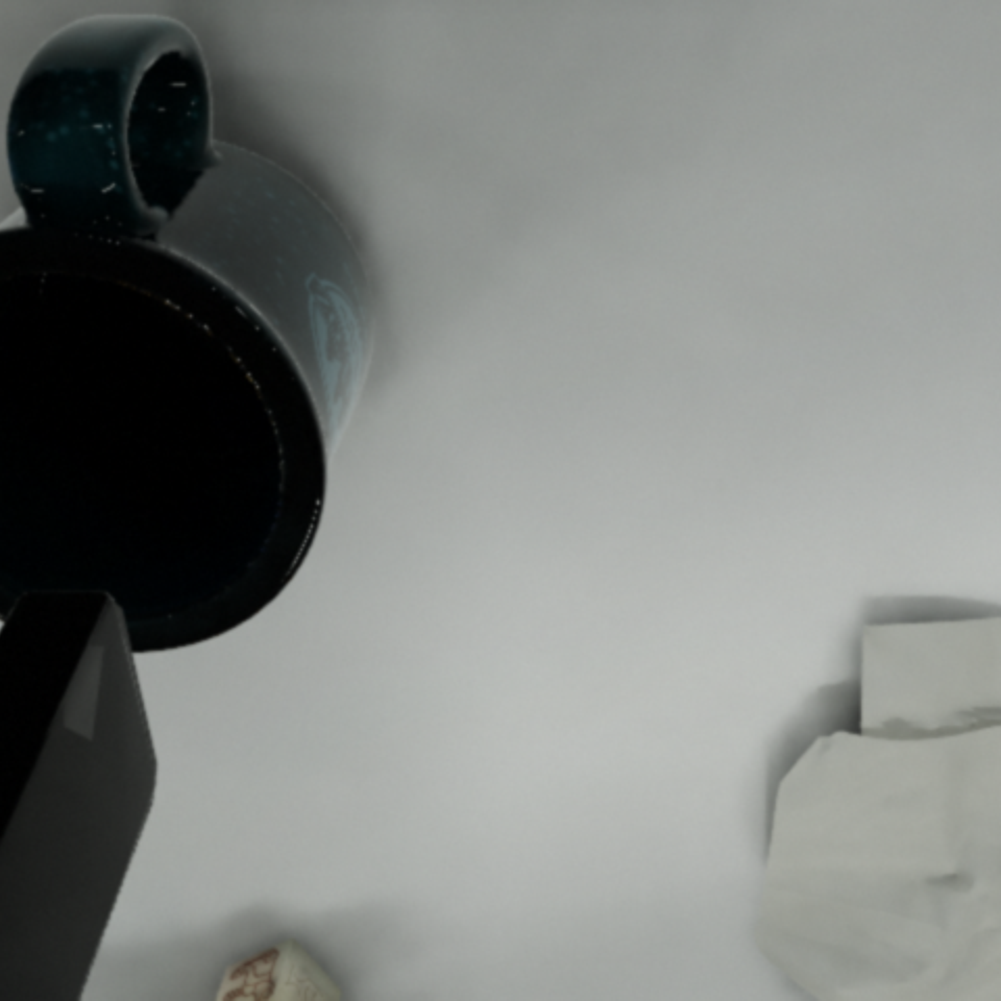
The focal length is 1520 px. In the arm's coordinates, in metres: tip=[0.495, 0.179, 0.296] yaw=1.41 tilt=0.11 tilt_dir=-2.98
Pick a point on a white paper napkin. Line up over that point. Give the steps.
White paper napkin: pixel (981, 910)
Going straight down, the gripper lands at: (666, 5)
Error right in the picture ≈ 0.106 m
Error up in the picture ≈ -0.278 m
Picture right, in the arm's axes = (cos(yaw), sin(yaw)) = (cos(1.41), sin(1.41)) = (0.160, 0.987)
Picture up, in the arm's axes = (-sin(yaw), cos(yaw)) = (-0.987, 0.160)
Move = error right × picture right + error up × picture up = 0.106 × (0.160, 0.987) + (-0.278) × (-0.987, 0.160) = (0.291, 0.060) m
Target = tip + move = (0.495, 0.179) + (0.291, 0.060) = (0.786, 0.239) m
Length of the move = √(0.291² + 0.060²) = 0.297 m
Already lined up (within 0.02 m)? 0.297 ≥ 0.02, so no
